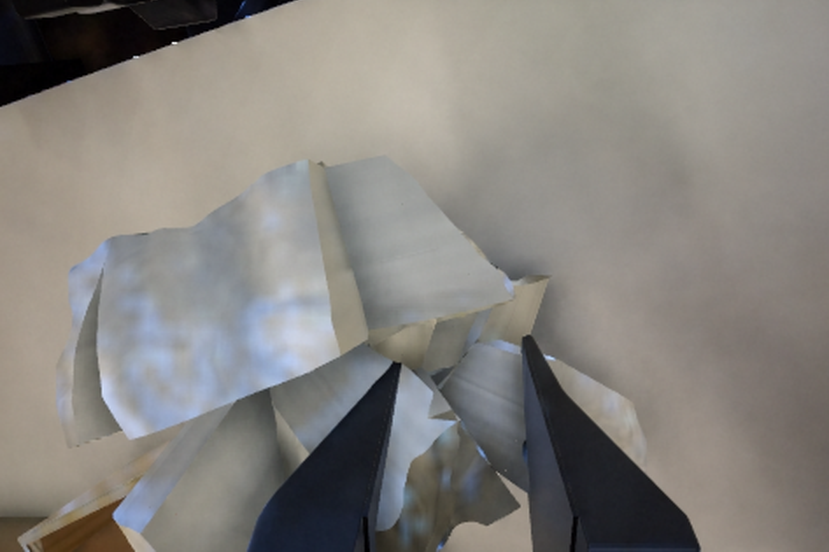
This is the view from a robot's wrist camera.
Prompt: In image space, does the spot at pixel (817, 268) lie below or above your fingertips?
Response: Above.

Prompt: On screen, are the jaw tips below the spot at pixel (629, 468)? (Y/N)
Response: N.

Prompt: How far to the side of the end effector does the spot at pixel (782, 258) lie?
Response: Right: 89 mm.

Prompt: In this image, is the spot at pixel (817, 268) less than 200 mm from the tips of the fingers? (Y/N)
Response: Y.

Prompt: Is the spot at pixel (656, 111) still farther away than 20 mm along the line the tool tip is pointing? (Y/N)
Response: Y.

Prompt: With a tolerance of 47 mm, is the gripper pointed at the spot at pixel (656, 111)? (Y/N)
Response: N.

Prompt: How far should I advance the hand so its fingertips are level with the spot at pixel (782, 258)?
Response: Roughly 11 mm.

